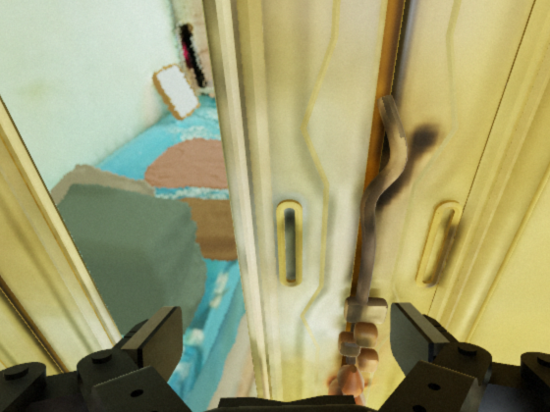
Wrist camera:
Question: Guess how far the spot at pixel [177, 38] is from the lens.
Options: 0.41 metres | 0.26 metres | 0.17 metres
Answer: 0.17 metres

Question: What distance separates the spot at pixel [460, 123] from the camera?
Options: 0.13 metres | 0.09 metres | 0.19 metres
Answer: 0.19 metres

Question: From the camera, how far is the spot at pixel [500, 340]?
Options: 0.30 metres | 0.14 metres
Answer: 0.30 metres

Question: Of the two, the spot at pixel [323, 283] and the spot at pixel [504, 68], which is closest to the camera?
Options: the spot at pixel [323, 283] | the spot at pixel [504, 68]
Answer: the spot at pixel [504, 68]

Question: At what distance from the camera does the spot at pixel [3, 277] appear?
Options: 0.65 metres | 0.30 metres
Answer: 0.30 metres

Question: Find out if the spot at pixel [70, 223] is farther than 0.12 metres from the camera
Options: No | Yes
Answer: Yes

Question: Calculate the distance from the spot at pixel [323, 283] to the spot at pixel [504, 68].
Options: 0.12 metres | 0.19 metres
Answer: 0.19 metres

